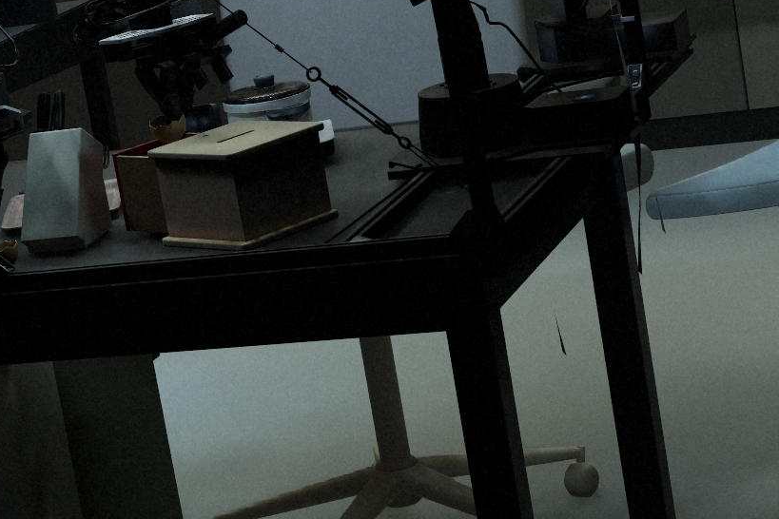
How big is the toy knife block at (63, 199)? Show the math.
True size ≈ 14.6 cm
Edge pixels: (57, 130), (68, 249)
Apparent size = √((68 − 57)² + (249 − 130)²) = 120 px
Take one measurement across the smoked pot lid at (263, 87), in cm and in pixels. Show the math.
True size ≈ 9.7 cm
Edge pixels: (226, 95), (300, 80)
Apparent size = √((300 − 226)² + (95 − 80)²) = 76 px
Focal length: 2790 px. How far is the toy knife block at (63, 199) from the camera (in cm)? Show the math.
Distance = focal length × true size ÷ apparent size = 2790 × 14.6 ÷ 120 = 339.4 cm
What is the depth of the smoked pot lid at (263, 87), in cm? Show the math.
Distance = focal length × true size ÷ apparent size = 2790 × 9.7 ÷ 76 = 356.1 cm
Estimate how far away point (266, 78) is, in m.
3.568
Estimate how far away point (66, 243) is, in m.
3.290
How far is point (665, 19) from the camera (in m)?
3.777
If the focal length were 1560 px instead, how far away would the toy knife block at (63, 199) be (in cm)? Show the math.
Distance = focal length × true size ÷ apparent size = 1560 × 14.6 ÷ 120 = 189.8 cm
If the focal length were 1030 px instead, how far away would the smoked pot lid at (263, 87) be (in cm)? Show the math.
Distance = focal length × true size ÷ apparent size = 1030 × 9.7 ÷ 76 = 131.5 cm
